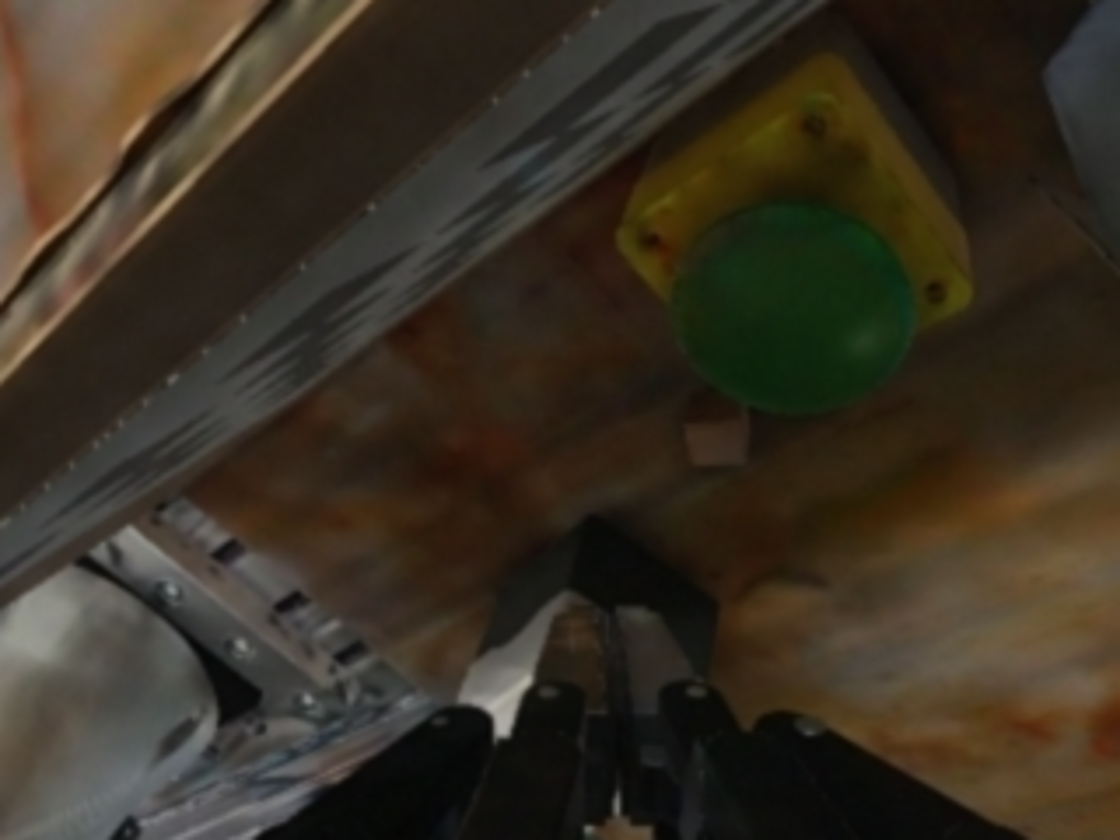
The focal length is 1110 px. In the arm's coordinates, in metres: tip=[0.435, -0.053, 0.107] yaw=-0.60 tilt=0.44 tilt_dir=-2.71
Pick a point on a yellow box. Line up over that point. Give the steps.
Yellow box: pixel (806, 173)
Where the gripper would land: (686, 325)
Error right in the image ≈ 0.024 m
Error up in the image ≈ 0.034 m
Image right, in the arm's axes = (cos(yaw), sin(yaw)) = (cos(-0.60), sin(-0.60)) = (0.825, -0.565)
Image up, in the arm's axes = (-sin(yaw), cos(yaw)) = (0.565, 0.825)
Move = error right * image right + error up * image up = 0.024 * (0.825, -0.565) + 0.034 * (0.565, 0.825) = (0.039, 0.014) m
New position = tip + move = (0.435, -0.053) + (0.039, 0.014) = (0.474, -0.039) m
Distance to move = sqrt(0.039^2 + 0.014^2) = 0.041 m
Lined up already (within 0.02 m)? 0.041 >= 0.02, so no
